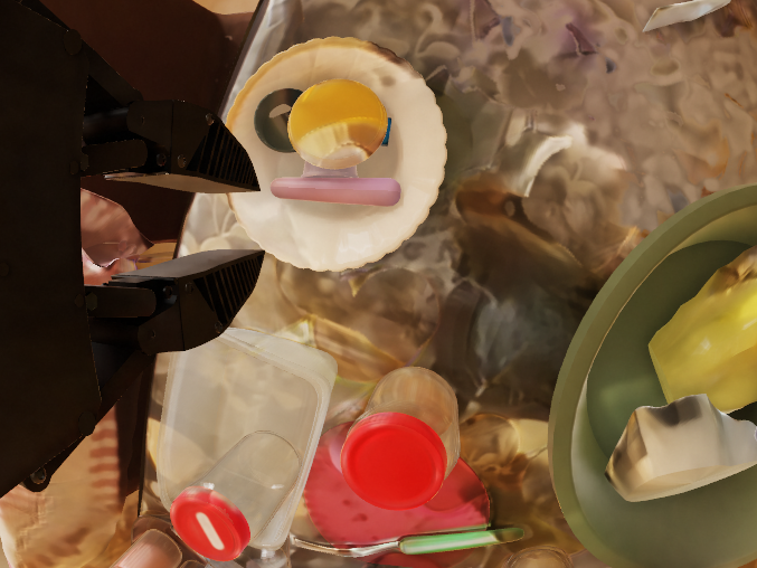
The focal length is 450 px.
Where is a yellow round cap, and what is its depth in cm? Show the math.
Position in the image: (344, 119)
Opposite edges: (287, 123), (388, 123)
Apparent span = 388 - 287 = 101 px
Actual span ≈ 6.5 cm
Depth = focal length * actual span / apparent span = 450 * 6.5 / 101 = 29.0 cm
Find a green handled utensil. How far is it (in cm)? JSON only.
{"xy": [462, 540], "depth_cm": 32.4}
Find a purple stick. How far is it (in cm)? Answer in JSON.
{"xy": [346, 190], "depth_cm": 28.6}
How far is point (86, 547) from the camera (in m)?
0.40
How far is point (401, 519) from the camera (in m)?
0.34
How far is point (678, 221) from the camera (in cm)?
22.0
